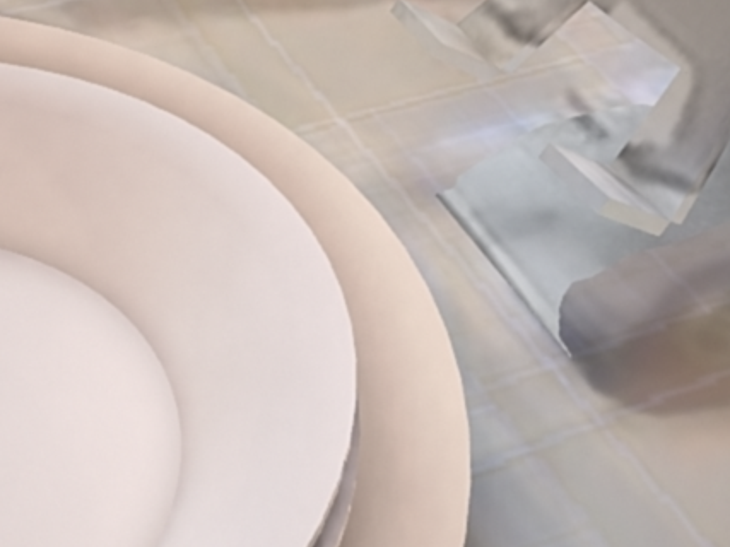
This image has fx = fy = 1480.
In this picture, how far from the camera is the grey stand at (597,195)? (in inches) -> 8.8 in
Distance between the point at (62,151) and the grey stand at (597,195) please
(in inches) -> 3.3 in
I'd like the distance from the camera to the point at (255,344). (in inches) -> 8.0 in
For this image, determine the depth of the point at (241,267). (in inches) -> 8.4 in
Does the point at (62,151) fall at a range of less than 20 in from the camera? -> Yep
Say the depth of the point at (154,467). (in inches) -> 7.9 in
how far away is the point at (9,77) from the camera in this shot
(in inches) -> 9.4 in
